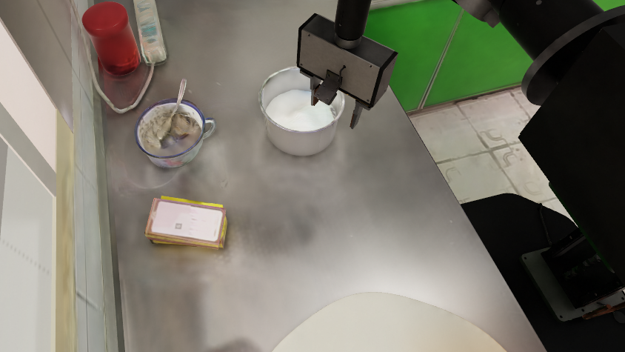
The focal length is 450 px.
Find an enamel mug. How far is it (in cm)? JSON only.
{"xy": [191, 127], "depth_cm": 86.5}
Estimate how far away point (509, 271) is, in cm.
116.1
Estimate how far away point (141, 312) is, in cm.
69.1
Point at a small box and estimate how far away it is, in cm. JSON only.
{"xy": [200, 217], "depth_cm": 70.5}
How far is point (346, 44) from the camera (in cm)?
62.7
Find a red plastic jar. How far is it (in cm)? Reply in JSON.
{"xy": [119, 50], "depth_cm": 92.8}
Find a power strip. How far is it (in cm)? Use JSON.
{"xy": [144, 23], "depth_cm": 103.7}
